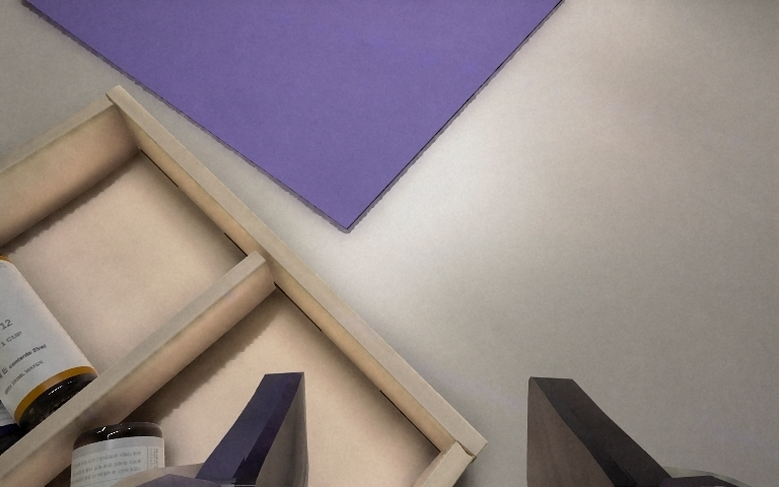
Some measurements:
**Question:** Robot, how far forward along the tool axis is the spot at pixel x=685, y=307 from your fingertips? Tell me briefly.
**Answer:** Around 107 mm forward.

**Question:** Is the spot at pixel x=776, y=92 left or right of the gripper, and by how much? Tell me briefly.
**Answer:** Close to 173 mm to the right.

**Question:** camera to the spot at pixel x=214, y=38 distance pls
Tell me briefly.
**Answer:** About 255 mm.

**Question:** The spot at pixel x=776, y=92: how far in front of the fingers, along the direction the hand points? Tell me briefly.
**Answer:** Something like 166 mm.

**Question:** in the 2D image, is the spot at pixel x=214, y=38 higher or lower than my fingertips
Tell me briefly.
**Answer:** The spot at pixel x=214, y=38 is higher in the 2D image.

